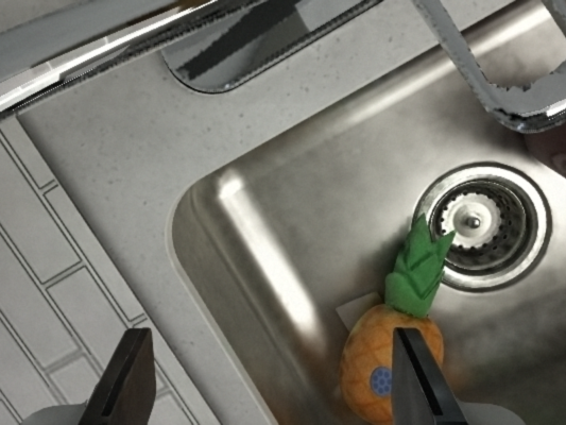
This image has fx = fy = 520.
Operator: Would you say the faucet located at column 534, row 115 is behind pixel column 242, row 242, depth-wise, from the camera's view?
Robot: no
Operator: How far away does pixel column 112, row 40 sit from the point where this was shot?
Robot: about 0.177 metres
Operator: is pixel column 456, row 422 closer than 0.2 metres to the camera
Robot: yes
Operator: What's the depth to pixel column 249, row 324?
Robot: about 0.407 metres
